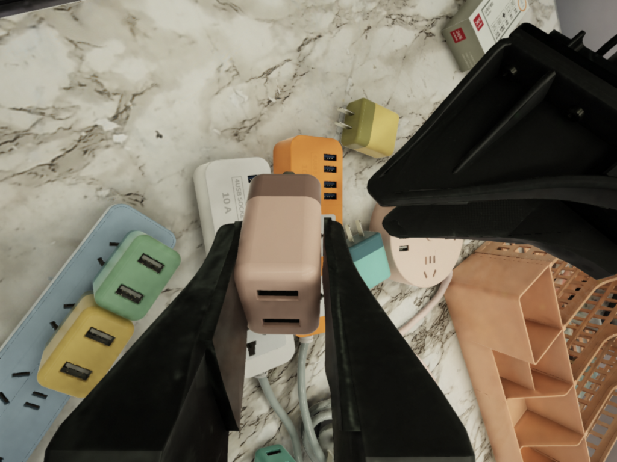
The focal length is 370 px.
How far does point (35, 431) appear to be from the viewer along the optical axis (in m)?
0.205

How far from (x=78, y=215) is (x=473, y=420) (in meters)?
0.505

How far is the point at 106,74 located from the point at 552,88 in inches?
9.81

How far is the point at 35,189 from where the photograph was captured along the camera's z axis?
222mm

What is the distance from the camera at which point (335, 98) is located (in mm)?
333

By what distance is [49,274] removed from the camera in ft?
0.747

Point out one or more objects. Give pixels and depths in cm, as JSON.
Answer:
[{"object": "yellow plug", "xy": [88, 329], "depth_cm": 17.6}, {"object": "green plug", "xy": [141, 263], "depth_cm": 18.9}, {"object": "pink plug", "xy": [276, 216], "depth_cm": 11.9}]

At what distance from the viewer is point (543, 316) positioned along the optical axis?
410 millimetres

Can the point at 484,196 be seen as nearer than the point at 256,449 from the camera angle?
Yes

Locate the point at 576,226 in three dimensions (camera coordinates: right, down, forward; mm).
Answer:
(143, -2, 194)

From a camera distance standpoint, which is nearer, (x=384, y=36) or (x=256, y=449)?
(x=256, y=449)

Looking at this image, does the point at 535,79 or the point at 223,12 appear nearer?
the point at 535,79

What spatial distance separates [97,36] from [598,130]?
276 millimetres

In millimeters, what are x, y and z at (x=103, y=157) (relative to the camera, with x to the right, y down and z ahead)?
(-134, -48, 239)

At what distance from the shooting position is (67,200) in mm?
230

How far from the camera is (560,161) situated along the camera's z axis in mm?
140

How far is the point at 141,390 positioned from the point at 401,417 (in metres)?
0.054

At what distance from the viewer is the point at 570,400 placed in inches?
17.11
